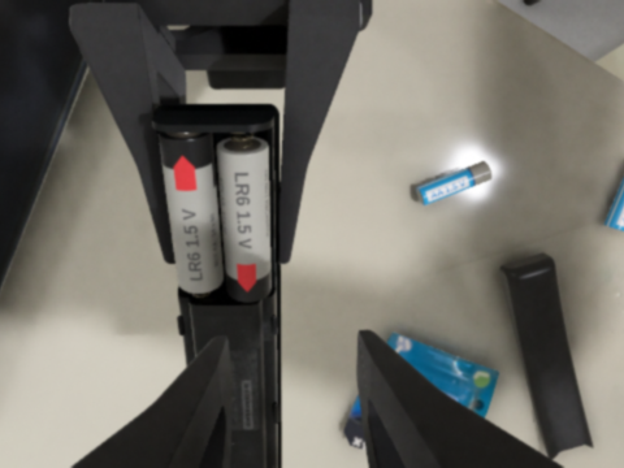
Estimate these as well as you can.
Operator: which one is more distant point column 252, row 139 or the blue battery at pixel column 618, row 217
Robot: blue battery at pixel column 618, row 217
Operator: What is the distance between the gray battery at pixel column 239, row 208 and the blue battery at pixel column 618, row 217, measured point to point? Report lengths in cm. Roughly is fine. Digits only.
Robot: 32
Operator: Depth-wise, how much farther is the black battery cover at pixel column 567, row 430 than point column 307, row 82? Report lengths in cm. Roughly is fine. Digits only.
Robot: 25
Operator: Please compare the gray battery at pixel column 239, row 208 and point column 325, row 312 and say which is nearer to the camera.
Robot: gray battery at pixel column 239, row 208
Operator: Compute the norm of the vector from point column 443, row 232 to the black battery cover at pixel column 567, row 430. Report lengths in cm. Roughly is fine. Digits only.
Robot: 18
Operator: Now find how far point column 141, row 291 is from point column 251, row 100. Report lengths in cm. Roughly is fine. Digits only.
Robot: 16
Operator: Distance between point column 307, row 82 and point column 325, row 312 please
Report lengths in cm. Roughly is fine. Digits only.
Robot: 26
